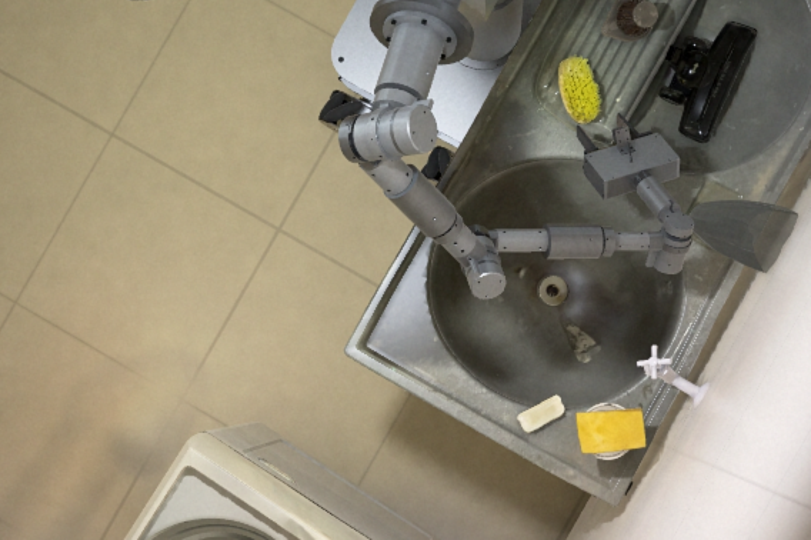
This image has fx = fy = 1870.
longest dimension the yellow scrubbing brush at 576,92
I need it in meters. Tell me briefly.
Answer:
About 0.13 meters.
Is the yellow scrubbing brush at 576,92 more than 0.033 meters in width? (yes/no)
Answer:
Yes
